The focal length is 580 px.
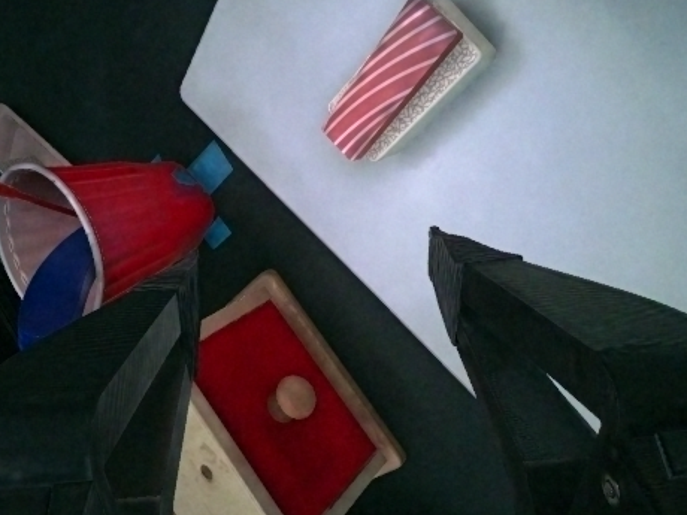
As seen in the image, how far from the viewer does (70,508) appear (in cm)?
6.9

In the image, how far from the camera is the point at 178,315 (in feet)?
0.39

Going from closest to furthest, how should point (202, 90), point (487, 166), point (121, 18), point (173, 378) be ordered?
point (173, 378) < point (487, 166) < point (202, 90) < point (121, 18)

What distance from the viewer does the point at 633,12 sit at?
0.23 metres

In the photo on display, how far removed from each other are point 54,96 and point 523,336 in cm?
45.5

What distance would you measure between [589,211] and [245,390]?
19.7cm

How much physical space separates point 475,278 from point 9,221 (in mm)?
320

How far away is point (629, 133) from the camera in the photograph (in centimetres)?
24.8

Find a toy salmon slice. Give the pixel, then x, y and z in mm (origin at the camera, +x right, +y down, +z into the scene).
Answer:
(374, 93), at (14, -74, 264)

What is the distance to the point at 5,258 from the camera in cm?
34.4

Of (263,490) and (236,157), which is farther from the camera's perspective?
(236,157)

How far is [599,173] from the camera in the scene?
25.9 centimetres

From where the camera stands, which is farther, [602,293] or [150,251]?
[150,251]

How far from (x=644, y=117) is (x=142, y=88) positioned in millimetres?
307

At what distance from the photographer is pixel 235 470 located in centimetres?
28.4

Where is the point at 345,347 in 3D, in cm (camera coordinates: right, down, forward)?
(0.1, 5.6, 36.9)

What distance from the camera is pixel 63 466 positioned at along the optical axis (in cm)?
7.1

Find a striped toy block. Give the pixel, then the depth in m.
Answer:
(420, 112), 0.266 m

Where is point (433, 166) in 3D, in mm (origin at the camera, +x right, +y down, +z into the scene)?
(45, -46, 296)
